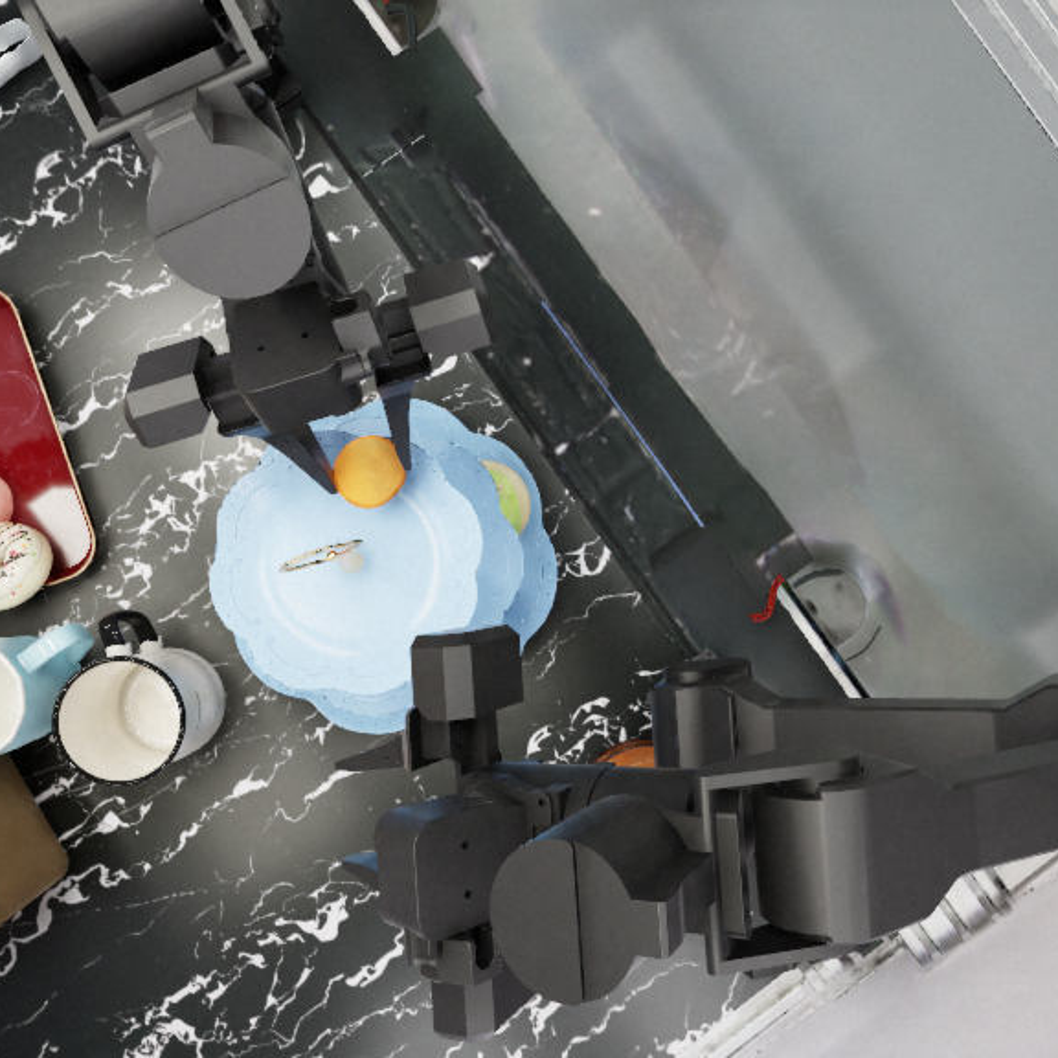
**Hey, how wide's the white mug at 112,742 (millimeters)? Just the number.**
99

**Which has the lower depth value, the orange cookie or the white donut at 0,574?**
orange cookie

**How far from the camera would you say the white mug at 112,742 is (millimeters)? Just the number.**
722

